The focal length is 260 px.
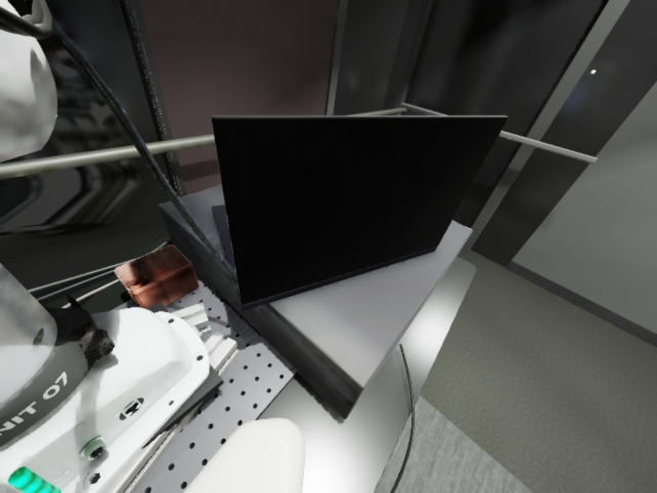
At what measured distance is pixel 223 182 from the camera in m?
0.212

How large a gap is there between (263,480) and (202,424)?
134 mm

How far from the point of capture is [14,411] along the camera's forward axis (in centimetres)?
18.2

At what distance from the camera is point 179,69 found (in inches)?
36.56

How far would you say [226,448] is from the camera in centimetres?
25.6

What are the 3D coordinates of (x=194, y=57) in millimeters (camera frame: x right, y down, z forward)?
(-495, -700, 944)

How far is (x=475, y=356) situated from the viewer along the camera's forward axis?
4.848ft

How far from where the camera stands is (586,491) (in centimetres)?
106.6

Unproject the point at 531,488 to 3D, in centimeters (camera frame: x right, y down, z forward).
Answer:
(83.2, 99.3, 104.9)

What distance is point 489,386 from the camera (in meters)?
1.353

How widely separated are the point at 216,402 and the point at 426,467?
1.139 m

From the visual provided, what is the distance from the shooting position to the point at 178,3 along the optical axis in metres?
0.838

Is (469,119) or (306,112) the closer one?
(469,119)

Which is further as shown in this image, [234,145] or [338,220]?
[338,220]

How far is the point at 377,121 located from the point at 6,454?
0.398 m

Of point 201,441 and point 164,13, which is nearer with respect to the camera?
point 201,441

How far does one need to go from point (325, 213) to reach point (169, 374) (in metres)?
0.260
